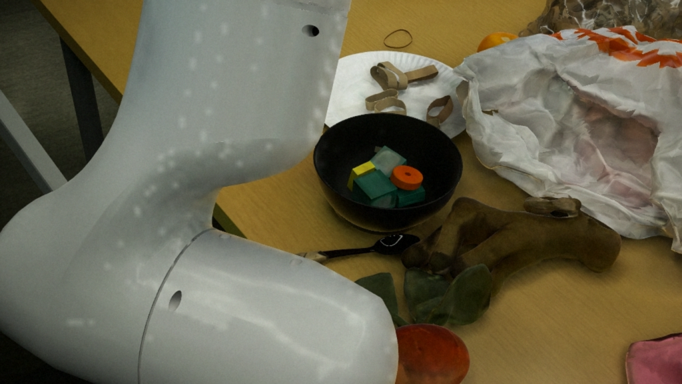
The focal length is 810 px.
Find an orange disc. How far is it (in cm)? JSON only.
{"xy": [407, 179], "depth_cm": 93.6}
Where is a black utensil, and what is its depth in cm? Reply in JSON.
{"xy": [395, 244], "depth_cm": 91.2}
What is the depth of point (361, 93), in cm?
113.2
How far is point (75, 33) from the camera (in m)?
1.227
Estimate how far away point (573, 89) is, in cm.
102.4
